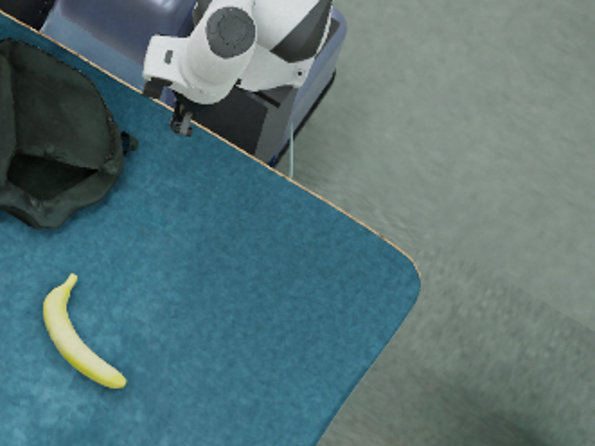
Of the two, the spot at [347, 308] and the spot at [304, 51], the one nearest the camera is the spot at [304, 51].
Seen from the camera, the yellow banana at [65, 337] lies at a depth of 2.96 m.
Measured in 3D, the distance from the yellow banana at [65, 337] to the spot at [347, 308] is 0.46 m.
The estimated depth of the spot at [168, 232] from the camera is 3.11 m.
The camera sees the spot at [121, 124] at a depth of 3.18 m.
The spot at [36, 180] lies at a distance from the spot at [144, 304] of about 0.27 m.
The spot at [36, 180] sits 3.10 m from the camera.
